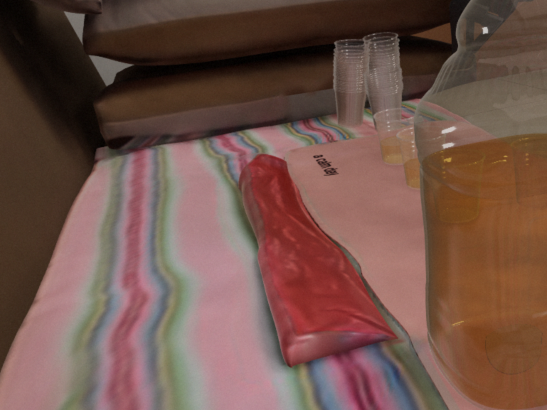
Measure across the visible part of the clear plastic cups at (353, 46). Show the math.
Real span ≈ 6.0 cm
Opposite edges: (335, 46), (369, 46)
Span in pixels = 369 - 335 = 34 px
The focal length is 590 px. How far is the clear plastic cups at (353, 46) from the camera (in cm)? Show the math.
Distance from the camera = focal length · real span / span in pixels = 590 · 6.0 / 34 = 104.1 cm
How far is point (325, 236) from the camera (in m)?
0.695
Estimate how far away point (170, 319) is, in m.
0.550
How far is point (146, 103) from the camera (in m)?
1.148
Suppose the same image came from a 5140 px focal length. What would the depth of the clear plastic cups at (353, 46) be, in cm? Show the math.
Distance from the camera = focal length · real span / span in pixels = 5140 · 6.0 / 34 = 907.1 cm
